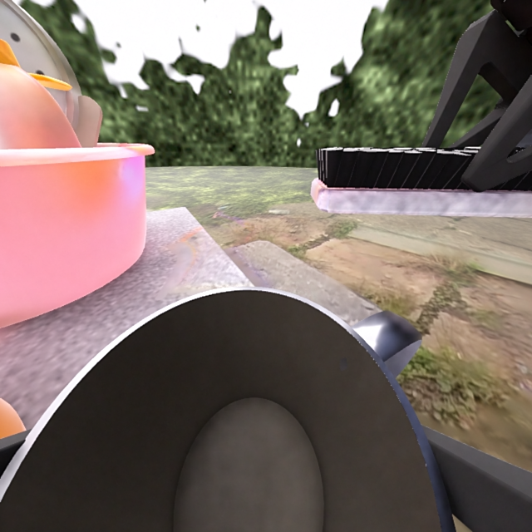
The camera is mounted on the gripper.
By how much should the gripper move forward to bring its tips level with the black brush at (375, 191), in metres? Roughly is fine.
It's 0.05 m.
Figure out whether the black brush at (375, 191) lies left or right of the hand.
Right, judging by the image.
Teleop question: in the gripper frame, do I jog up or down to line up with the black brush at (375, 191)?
Move the gripper up.
